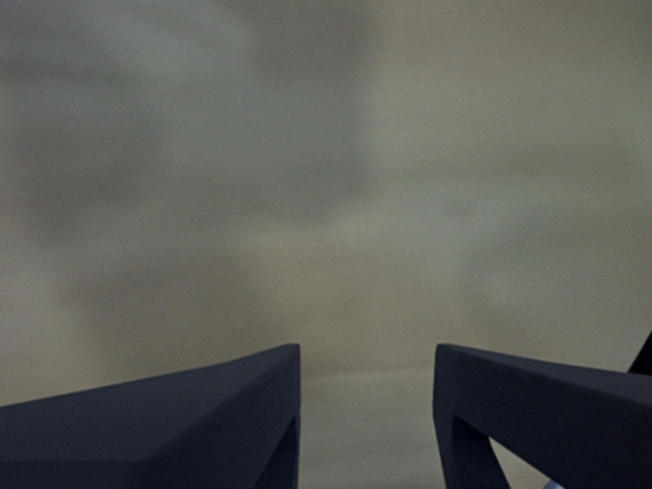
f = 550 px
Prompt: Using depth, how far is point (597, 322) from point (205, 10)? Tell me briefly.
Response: Looks like 7.1 inches.

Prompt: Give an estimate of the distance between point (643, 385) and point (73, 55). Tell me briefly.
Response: It's about 7.6 inches.

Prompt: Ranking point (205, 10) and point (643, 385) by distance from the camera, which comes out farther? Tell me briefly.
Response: Point (205, 10) is the more distant one.

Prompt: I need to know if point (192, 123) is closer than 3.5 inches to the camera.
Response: No

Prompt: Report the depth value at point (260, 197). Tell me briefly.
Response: Point (260, 197) sits about 7.7 inches away.

